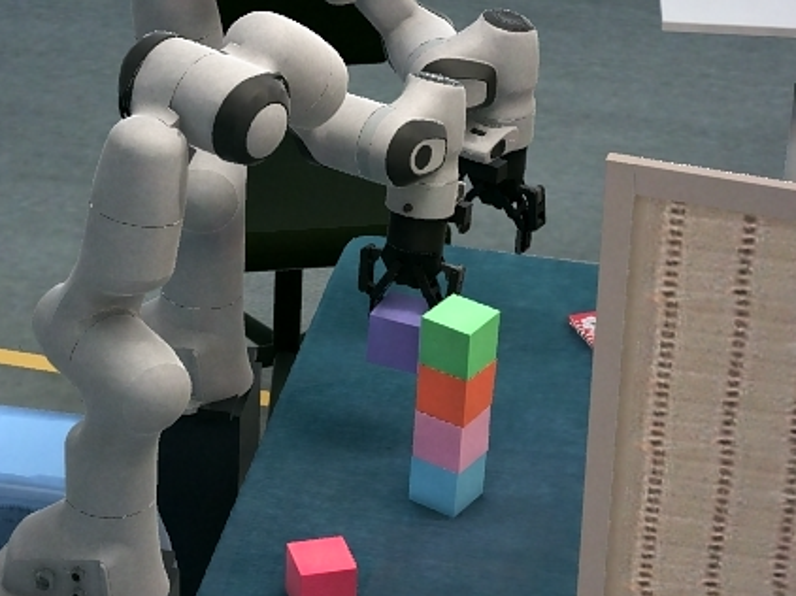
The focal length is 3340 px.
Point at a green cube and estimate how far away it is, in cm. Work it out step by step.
Pixel: (455, 338)
Edge pixels: (445, 373), (471, 301)
Apparent span = √((471 − 445)² + (373 − 301)²) = 77 px
Real span ≈ 9.6 cm
Distance = focal length × real span ÷ apparent span = 3340 × 9.6 ÷ 77 = 416.4 cm
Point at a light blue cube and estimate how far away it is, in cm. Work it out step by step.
Pixel: (440, 493)
Edge pixels: (409, 484), (482, 484)
Apparent span = 482 − 409 = 73 px
Real span ≈ 9.4 cm
Distance = focal length × real span ÷ apparent span = 3340 × 9.4 ÷ 73 = 430.1 cm
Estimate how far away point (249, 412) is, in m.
4.523
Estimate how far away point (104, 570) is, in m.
3.991
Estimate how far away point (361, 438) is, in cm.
441.0
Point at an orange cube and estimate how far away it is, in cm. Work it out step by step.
Pixel: (451, 402)
Edge pixels: (417, 390), (491, 395)
Apparent span = √((491 − 417)² + (395 − 390)²) = 74 px
Real span ≈ 9.6 cm
Distance = focal length × real span ÷ apparent span = 3340 × 9.6 ÷ 74 = 433.3 cm
